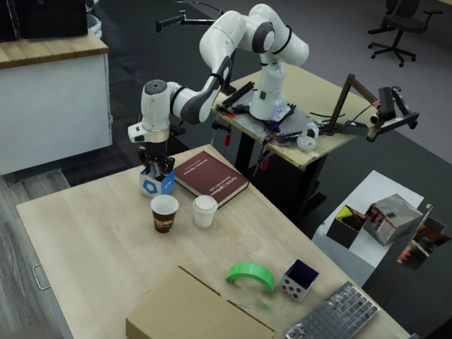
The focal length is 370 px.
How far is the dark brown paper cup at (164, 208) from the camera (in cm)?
123.7
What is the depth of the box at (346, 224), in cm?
167.5
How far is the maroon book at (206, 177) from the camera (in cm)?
150.5
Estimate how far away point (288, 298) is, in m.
1.117
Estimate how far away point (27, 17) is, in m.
2.140
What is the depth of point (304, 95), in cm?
212.1
